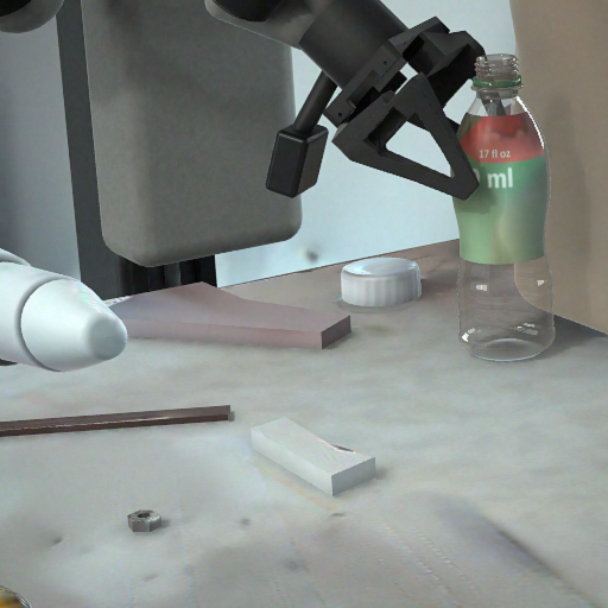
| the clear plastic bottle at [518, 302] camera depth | 1.3 m |
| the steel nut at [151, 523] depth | 1.1 m |
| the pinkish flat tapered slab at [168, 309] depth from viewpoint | 1.5 m |
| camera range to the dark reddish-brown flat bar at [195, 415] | 1.3 m |
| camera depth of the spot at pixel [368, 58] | 1.3 m |
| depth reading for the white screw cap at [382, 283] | 1.5 m |
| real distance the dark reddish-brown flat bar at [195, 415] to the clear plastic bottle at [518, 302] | 0.2 m |
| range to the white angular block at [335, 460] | 1.2 m |
